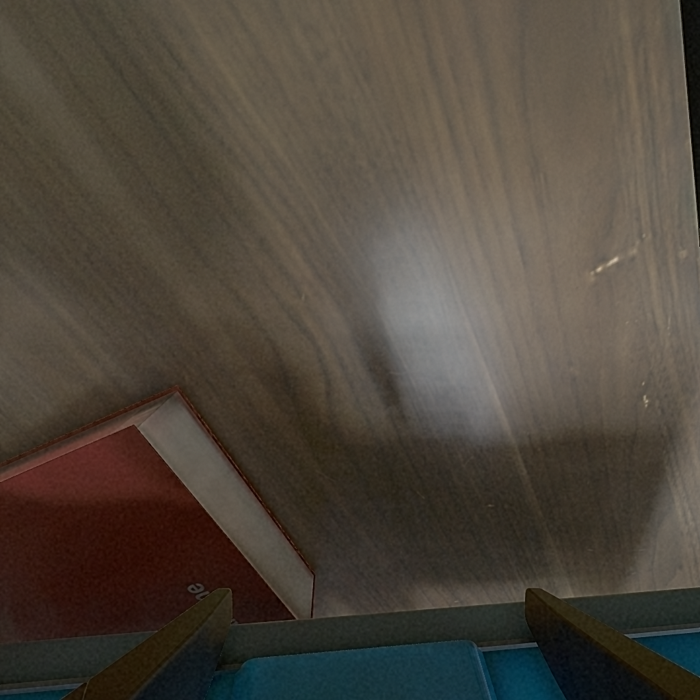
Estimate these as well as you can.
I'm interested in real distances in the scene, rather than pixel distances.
**Question:** I'm wondering how far the spot at x=693, y=289 is from the spot at x=528, y=145. No need to be exact. Tell me briefly.
**Answer:** Roughly 4 inches.

**Question:** how far the spot at x=666, y=355 from the spot at x=387, y=452
No need to be exact. Tell me briefly.
**Answer:** About 6 inches, straight-line.

**Question:** Is the spot at x=693, y=289 more in the foreground than the spot at x=528, y=145?
**Answer:** no

**Question:** how far apart the spot at x=162, y=360 and the spot at x=649, y=279
No need to be exact. Tell me briefly.
**Answer:** About 9 inches.

**Question:** Please report the distance between the lens and the spot at x=162, y=360. No need to be exact. Tell me briefly.
**Answer:** Estimated at 6 inches.

**Question:** Looking at this photo, what's the depth of the spot at x=387, y=452? No need to be exact. Tell me briefly.
**Answer:** 7 inches or so.

**Question:** From the camera, how far is the spot at x=333, y=370? No need to be exact. Tell me briefly.
**Answer:** About 6 inches from the camera.

